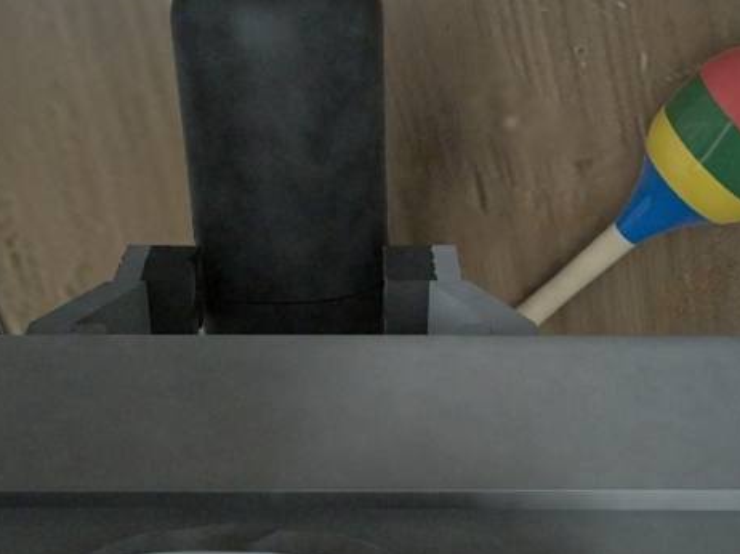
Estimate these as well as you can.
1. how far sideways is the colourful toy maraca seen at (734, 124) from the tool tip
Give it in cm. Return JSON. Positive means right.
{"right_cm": 14.3}
